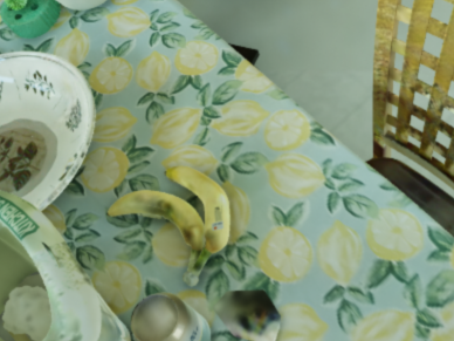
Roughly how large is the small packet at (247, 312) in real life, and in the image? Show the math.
Actual span ~ 9.2 cm
Edge pixels: (215, 303), (280, 322)
Span in pixels = sqrt((280 - 215)**2 + (322 - 303)**2) = 68 px
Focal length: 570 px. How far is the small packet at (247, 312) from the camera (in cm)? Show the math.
Depth = focal length * actual span / span in pixels = 570 * 9.2 / 68 = 77.1 cm
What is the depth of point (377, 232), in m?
0.774
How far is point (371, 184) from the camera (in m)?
0.812
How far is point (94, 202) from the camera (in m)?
0.858
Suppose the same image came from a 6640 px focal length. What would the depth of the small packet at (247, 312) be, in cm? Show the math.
Depth = focal length * actual span / span in pixels = 6640 * 9.2 / 68 = 898.4 cm
